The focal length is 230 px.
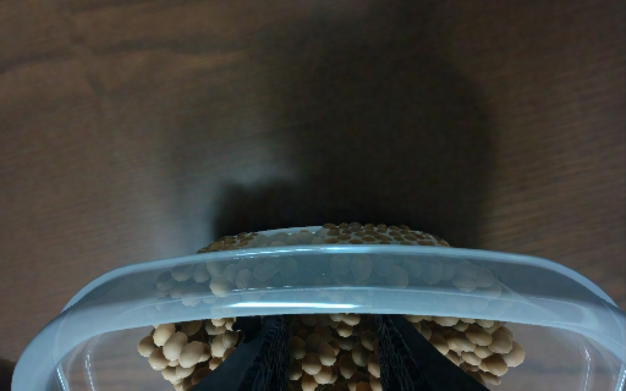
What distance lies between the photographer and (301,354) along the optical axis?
0.084m

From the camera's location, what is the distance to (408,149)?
111 mm

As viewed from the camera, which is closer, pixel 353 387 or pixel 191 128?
pixel 353 387

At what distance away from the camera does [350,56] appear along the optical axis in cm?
10.1

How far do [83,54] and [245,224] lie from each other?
0.108 metres

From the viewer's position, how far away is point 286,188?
0.119 m

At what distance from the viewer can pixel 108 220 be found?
0.127m

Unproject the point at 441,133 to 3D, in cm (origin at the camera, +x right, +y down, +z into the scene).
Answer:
(6.2, -2.9, 10.9)

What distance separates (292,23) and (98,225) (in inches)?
5.79

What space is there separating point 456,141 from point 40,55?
199mm

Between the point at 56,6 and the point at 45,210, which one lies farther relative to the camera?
the point at 45,210

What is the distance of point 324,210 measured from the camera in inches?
4.76

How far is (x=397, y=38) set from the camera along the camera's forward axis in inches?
3.89

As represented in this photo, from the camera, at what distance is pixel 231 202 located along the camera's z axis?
0.399 ft

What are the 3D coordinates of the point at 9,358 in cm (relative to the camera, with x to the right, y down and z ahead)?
(-21.0, 11.3, 15.8)

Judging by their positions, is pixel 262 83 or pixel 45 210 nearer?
pixel 262 83

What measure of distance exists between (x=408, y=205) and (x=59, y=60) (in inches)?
7.15
